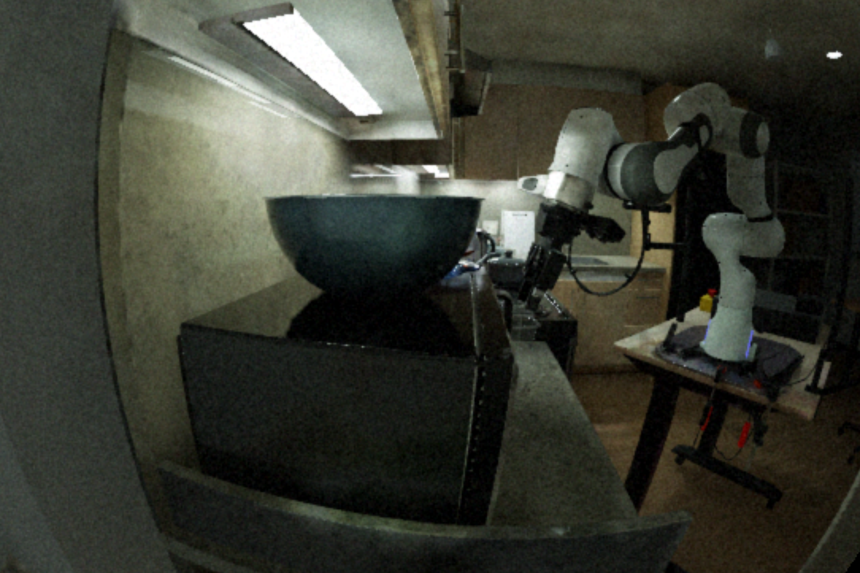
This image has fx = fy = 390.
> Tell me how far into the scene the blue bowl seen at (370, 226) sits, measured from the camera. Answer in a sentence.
The camera is separated from the blue bowl seen at (370, 226) by 39 cm.
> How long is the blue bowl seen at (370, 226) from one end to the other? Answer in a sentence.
Based on the photo, the length of the blue bowl seen at (370, 226) is estimated at 22 cm.
